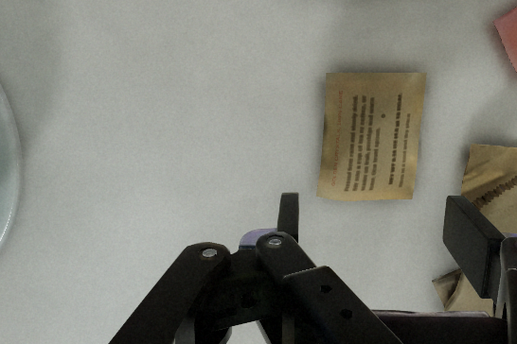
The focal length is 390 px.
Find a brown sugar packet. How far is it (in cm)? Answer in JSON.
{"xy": [358, 164], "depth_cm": 18.4}
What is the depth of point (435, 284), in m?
0.205
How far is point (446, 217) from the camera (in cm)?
16.1
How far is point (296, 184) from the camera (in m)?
0.194
